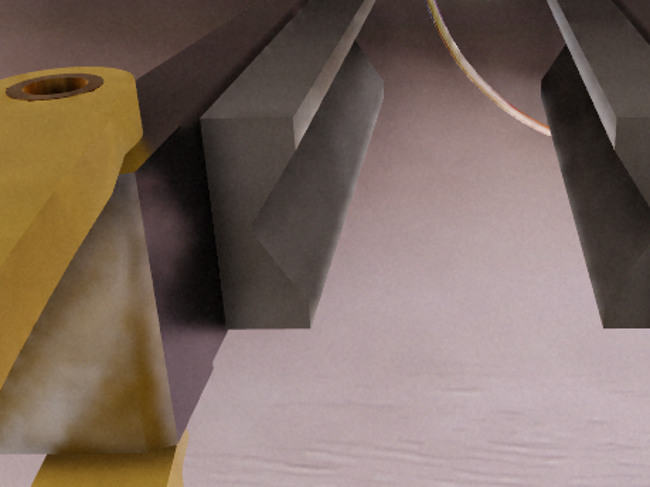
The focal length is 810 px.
Q: Verify: the spot at pixel x=268, y=217 has smaller depth from the camera than the thin curved cord at x=434, y=16.
A: yes
Q: From where this photo was taken, how far away is the spot at pixel x=603, y=70?
A: 73 mm
Q: Could you estimate how far the spot at pixel x=191, y=363 is from the camera?
A: 68 mm
Q: Work out how far the spot at pixel x=211, y=214 is from the camera's viewpoint.
A: 72 mm
Q: What distance is there between the thin curved cord at x=434, y=16 and the spot at pixel x=191, y=363?
A: 83 mm
